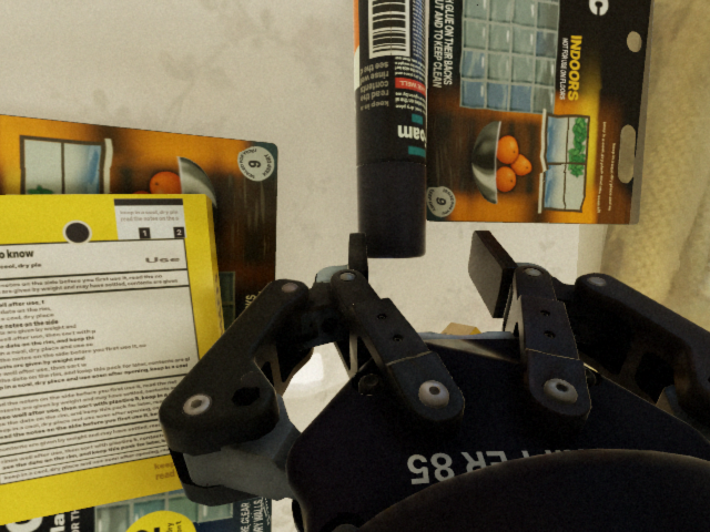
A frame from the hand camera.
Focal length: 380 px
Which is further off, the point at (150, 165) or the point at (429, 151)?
The point at (429, 151)
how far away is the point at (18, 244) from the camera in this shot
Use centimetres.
Around 12.6cm
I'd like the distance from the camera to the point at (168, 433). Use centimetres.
Around 7.7cm
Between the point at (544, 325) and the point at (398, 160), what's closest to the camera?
The point at (544, 325)
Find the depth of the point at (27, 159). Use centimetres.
Around 14.3cm
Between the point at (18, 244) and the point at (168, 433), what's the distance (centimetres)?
Around 9.6cm
